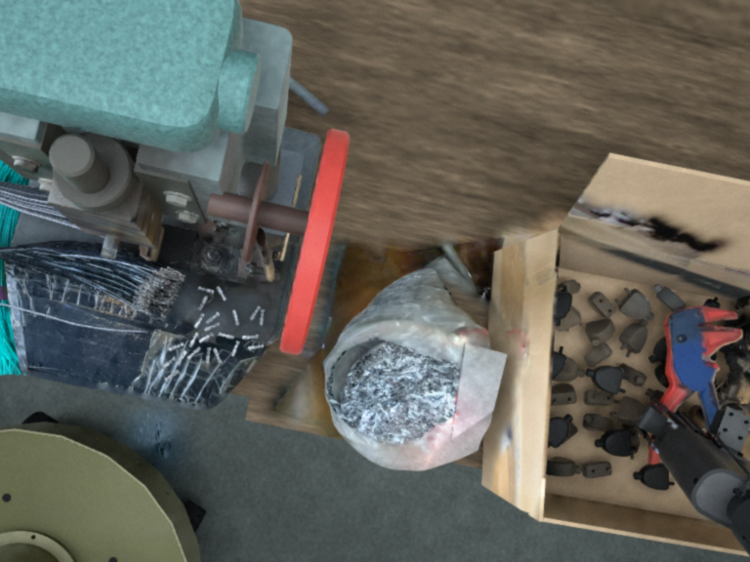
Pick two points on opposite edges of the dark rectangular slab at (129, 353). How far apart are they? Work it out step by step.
Actual size ≈ 24.0 cm
Opposite edges: (9, 314), (233, 388)
Size in the image = √((233 - 9)² + (388 - 314)²) = 236 px
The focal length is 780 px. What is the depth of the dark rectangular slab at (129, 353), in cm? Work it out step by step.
Depth = focal length × actual size / size in the image = 780 × 24.0 / 236 = 79.3 cm
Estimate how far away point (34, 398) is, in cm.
152.8
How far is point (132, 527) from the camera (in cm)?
118.9
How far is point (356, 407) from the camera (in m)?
0.82
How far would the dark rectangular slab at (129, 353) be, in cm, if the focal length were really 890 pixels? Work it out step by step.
Depth = focal length × actual size / size in the image = 890 × 24.0 / 236 = 90.5 cm
